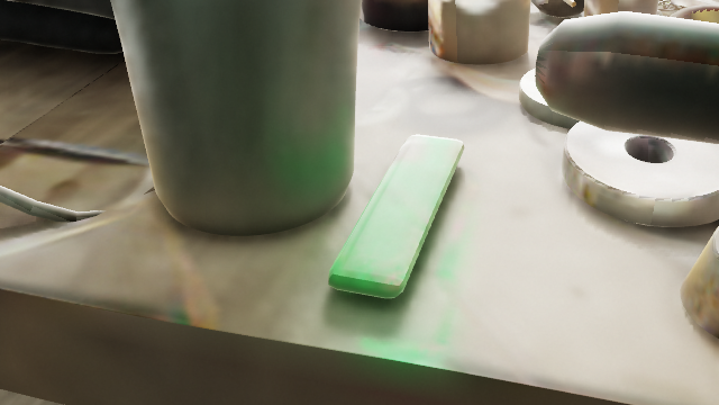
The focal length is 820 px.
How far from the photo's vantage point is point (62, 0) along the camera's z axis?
0.284 m

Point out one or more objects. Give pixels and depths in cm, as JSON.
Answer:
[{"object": "pale green bar", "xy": [404, 197], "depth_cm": 20.8}, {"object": "white cable", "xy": [47, 214], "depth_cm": 21.5}]

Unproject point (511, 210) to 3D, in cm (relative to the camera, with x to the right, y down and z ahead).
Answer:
(4.1, 0.2, 21.8)

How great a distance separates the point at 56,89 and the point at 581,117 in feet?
0.662

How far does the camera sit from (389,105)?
0.279m

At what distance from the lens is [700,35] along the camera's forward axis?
0.511ft

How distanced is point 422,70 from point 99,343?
16.5cm

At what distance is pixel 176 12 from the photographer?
0.592 feet

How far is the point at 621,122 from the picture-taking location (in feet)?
0.537

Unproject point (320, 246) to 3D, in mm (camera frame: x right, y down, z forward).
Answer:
(-10, 11, 205)

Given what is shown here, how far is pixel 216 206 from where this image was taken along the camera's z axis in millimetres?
204

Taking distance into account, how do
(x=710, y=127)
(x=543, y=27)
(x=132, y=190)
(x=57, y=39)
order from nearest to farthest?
1. (x=710, y=127)
2. (x=132, y=190)
3. (x=57, y=39)
4. (x=543, y=27)

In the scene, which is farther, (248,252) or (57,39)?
(57,39)

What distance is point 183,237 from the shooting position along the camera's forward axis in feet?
0.687

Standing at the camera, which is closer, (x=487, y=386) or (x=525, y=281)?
(x=487, y=386)

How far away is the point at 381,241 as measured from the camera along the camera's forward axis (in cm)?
19.1

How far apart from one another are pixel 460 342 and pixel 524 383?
0.017 m
